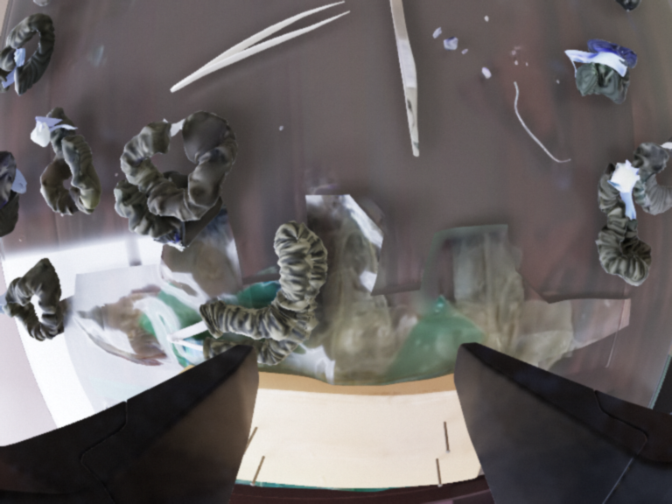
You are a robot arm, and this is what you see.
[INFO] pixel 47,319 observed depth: 16.7 centimeters
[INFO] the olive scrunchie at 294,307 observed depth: 15.9 centimeters
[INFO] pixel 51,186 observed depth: 14.6 centimeters
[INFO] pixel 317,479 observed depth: 17.7 centimeters
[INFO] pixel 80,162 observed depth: 14.3 centimeters
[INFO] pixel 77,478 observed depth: 2.1 centimeters
